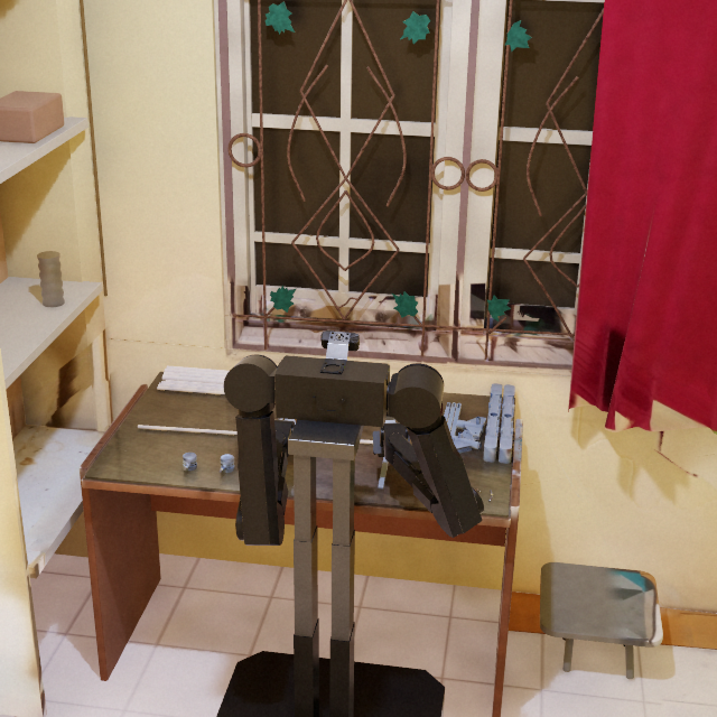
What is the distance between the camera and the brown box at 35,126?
It's about 3.18 m away.

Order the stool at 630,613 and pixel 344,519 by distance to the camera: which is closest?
I'd say pixel 344,519.

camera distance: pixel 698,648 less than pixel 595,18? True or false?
false

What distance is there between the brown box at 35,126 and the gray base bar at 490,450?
approx 1.59 m

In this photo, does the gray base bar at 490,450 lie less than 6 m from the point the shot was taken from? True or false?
true

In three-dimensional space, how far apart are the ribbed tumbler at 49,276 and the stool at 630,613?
About 2.10 m apart.

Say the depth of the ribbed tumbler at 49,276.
Looks like 3.48 m.

